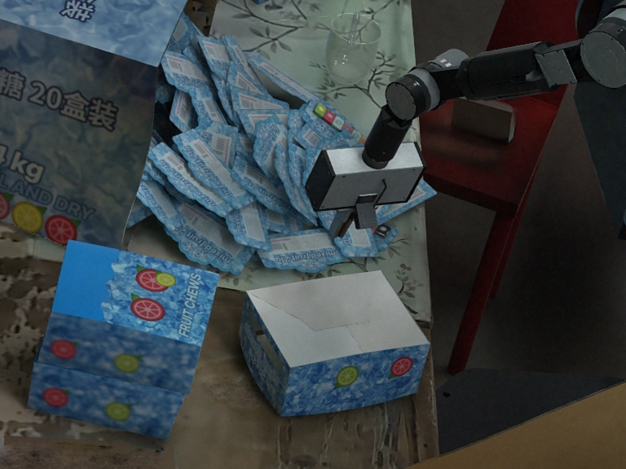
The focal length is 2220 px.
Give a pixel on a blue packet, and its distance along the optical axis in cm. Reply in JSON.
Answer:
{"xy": [171, 65], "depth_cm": 333.5}

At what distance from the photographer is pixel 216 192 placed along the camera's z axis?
3229mm

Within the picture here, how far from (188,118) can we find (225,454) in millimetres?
616

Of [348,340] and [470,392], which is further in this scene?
[470,392]

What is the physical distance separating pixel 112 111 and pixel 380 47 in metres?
0.79

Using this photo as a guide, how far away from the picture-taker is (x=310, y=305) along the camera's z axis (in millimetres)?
3064

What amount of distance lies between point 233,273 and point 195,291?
294 mm

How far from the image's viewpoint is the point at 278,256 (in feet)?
10.65

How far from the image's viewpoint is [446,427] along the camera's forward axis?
3699 millimetres

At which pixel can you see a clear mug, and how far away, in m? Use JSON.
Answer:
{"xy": [361, 32], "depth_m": 3.654}

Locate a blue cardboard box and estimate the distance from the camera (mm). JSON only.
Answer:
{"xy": [297, 372], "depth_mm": 2972}

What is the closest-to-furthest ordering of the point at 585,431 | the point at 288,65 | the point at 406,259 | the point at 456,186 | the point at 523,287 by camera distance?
the point at 585,431
the point at 406,259
the point at 288,65
the point at 456,186
the point at 523,287

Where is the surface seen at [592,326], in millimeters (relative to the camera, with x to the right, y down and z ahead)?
(562, 186, 4462)

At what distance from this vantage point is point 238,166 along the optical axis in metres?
3.31

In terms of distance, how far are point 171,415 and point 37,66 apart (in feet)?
1.76

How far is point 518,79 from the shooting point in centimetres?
269.3

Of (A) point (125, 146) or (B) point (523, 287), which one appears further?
(B) point (523, 287)

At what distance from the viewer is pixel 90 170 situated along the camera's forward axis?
3.12 meters

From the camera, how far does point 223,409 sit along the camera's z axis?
301.6 centimetres

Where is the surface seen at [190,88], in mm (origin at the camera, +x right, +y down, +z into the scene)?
(-185, -221, 3348)
